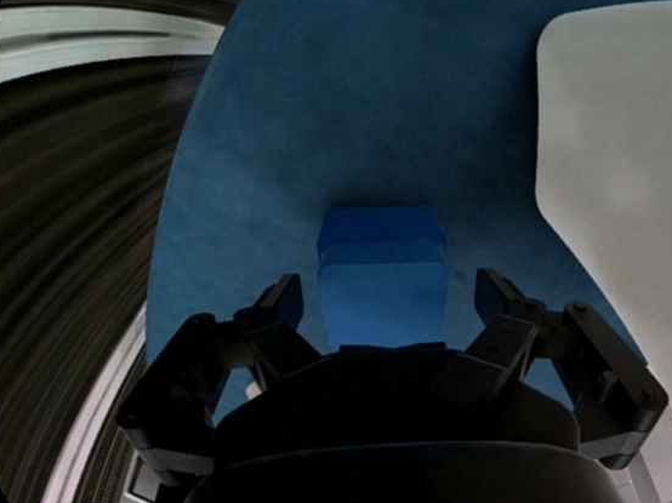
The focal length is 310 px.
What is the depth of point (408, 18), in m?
0.125
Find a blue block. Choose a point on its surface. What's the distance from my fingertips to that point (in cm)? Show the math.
Where the fingertips would meet: pixel (388, 285), depth ≈ 15.3 cm
Blue block: pixel (402, 304), depth ≈ 14.9 cm
Ahead = object depth - fingertip depth = 14.9 - 15.3 = -0.4 cm
Right of the fingertips ≈ 0.6 cm
Down from the fingertips ≈ 0.9 cm
Distance = √(ahead² + right² + down²) = √((-0.4)² + 0.6² + 0.9²) = 1.2 cm
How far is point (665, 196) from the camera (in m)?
0.066
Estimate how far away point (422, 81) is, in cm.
14.3
